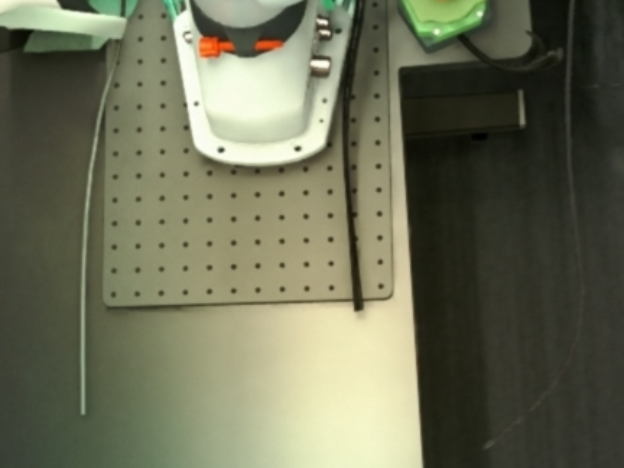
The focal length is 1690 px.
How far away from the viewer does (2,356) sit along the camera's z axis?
5.800ft

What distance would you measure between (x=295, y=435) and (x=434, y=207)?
0.96m

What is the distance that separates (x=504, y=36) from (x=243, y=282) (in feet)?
1.25

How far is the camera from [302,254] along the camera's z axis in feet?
5.74

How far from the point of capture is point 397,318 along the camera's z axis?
5.701ft

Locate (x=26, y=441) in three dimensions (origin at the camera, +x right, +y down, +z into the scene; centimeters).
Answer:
(-29.7, 21.6, 174.6)

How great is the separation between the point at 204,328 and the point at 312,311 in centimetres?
11.4

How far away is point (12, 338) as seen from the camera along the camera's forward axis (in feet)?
5.81

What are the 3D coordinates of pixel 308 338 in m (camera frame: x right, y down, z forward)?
(-0.004, 0.108, 1.742)

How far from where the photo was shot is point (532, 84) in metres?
2.65

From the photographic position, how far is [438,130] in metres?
2.56

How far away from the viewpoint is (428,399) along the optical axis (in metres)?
2.56

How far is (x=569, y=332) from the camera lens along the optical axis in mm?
2564

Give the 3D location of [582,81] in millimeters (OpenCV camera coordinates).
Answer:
(421, -237, 2645)

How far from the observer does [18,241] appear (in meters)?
1.79

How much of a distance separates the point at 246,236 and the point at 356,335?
15.4 cm
